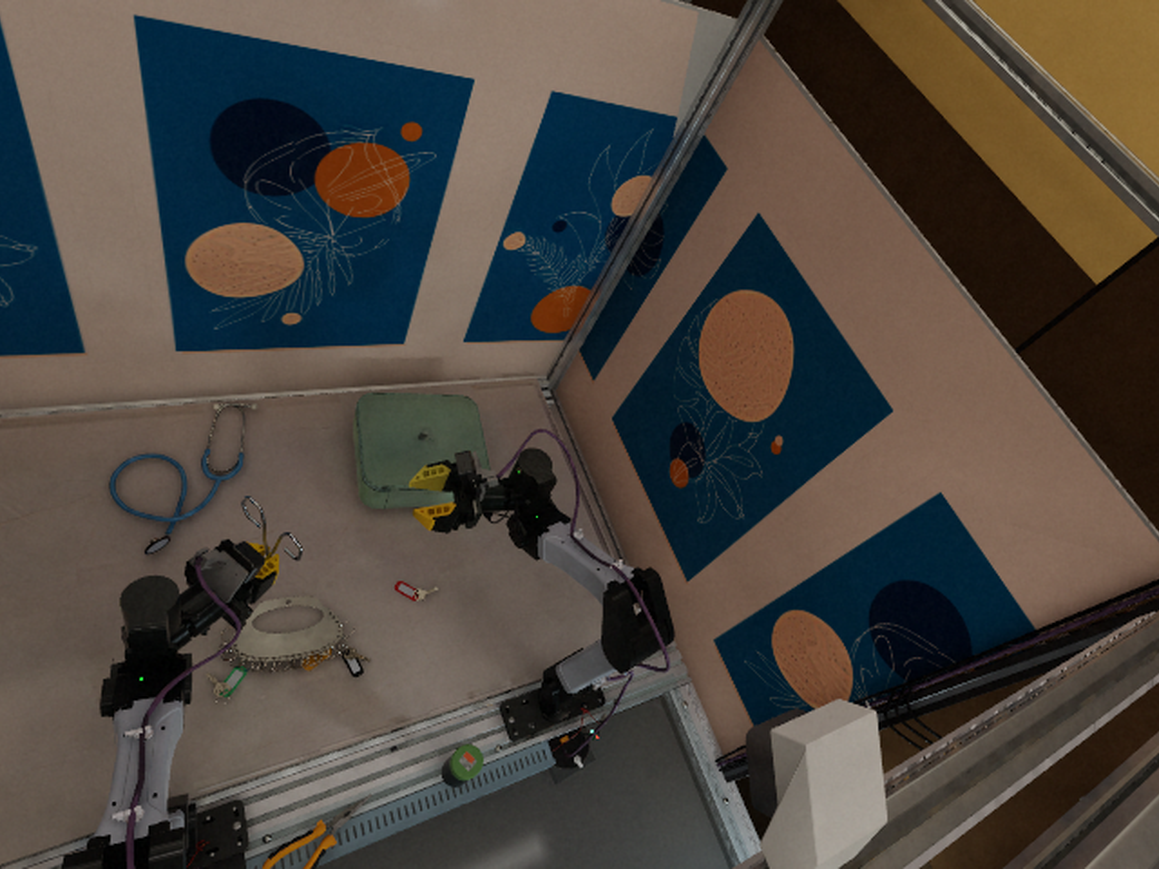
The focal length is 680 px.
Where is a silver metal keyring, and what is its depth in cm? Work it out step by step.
Pixel: (314, 638)
Opposite edges: (282, 597), (282, 660)
Span in the image = 660 - 597 = 63 px
Physical span ≈ 11.2 cm
Distance from the camera = focal length × physical span / span in the image = 680 × 11.2 / 63 = 120.9 cm
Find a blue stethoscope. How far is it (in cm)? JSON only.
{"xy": [153, 549], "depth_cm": 113.2}
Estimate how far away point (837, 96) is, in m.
1.115
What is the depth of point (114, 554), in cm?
112.1
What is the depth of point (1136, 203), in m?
0.681
